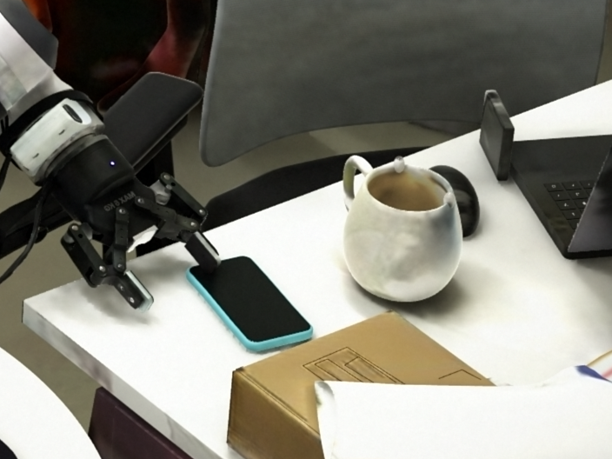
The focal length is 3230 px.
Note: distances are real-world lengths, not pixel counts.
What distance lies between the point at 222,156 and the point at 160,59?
1.002m

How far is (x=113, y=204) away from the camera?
301.5cm

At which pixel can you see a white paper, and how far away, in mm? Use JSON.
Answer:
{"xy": [362, 420], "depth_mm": 2692}

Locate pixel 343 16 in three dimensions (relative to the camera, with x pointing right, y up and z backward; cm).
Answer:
(4.2, 23.8, -361.6)

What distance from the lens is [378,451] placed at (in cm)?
266.1

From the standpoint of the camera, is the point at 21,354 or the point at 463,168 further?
the point at 21,354

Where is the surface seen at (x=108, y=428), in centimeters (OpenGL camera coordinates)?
(-18.1, -18.2, -295.0)

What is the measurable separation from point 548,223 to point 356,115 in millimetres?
624

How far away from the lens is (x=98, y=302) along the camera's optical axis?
3005 mm

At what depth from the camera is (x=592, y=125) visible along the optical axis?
11.057ft

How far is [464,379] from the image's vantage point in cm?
280.1

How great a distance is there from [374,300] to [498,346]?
132 mm

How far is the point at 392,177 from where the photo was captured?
3071 mm

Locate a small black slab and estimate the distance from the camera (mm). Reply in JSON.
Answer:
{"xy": [490, 131], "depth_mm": 3270}

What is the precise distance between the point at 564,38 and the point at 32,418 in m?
1.088

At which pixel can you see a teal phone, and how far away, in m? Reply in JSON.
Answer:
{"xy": [269, 316], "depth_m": 2.989}

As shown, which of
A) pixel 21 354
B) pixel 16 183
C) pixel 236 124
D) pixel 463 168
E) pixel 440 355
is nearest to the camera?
pixel 440 355

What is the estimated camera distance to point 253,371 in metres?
2.784

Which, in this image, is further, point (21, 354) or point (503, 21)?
point (21, 354)

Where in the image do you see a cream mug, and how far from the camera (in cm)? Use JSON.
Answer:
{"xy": [399, 208], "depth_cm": 310.3}

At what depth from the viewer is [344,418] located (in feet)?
8.831
